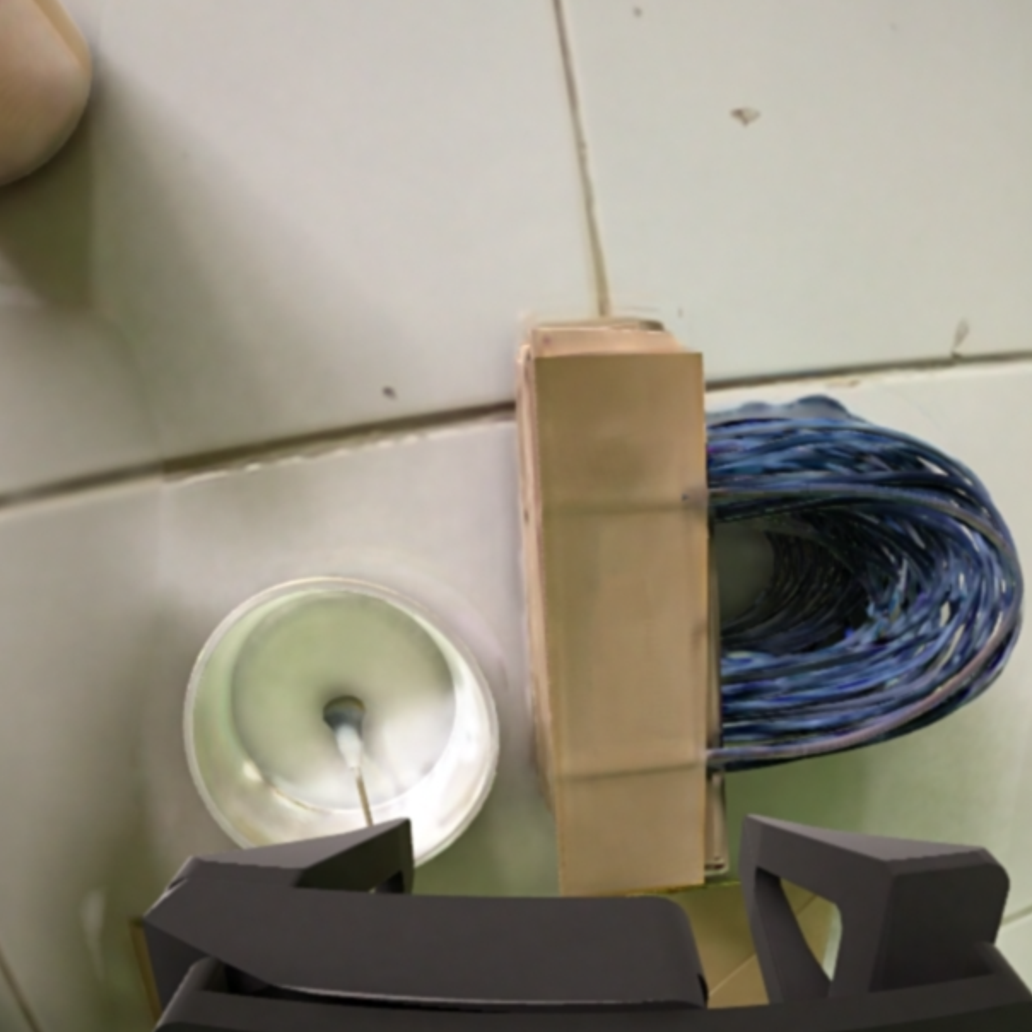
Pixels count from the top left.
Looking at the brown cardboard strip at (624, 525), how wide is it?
0.045 m
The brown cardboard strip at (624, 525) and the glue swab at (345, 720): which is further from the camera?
The glue swab
